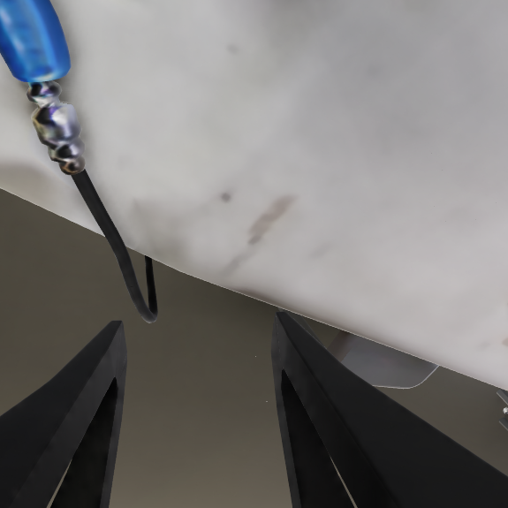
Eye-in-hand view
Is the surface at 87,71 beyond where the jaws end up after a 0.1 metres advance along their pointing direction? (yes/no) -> yes
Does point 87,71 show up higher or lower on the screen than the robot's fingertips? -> higher
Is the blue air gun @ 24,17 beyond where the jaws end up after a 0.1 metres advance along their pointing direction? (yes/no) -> yes
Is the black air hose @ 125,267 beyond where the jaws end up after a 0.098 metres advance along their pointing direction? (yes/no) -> yes
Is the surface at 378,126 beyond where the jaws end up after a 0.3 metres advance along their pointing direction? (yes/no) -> no
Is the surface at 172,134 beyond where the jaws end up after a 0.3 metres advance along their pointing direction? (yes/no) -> no
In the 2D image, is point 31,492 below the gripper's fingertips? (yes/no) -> yes
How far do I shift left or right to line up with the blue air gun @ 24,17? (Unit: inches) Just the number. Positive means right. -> -3.0
